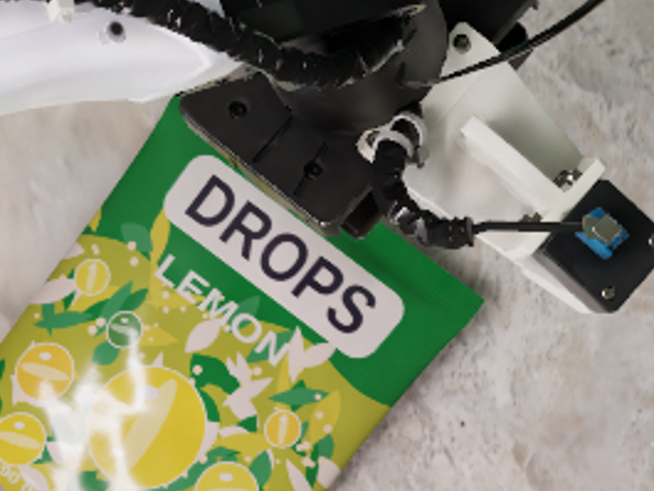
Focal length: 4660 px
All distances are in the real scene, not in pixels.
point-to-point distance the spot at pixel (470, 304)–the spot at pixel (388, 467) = 0.2 feet.
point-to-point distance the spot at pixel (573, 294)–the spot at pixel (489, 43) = 0.3 feet.
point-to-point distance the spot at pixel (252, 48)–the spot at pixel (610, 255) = 0.6 feet.
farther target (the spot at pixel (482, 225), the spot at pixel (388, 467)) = The spot at pixel (388, 467).
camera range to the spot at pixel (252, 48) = 4.0 feet.
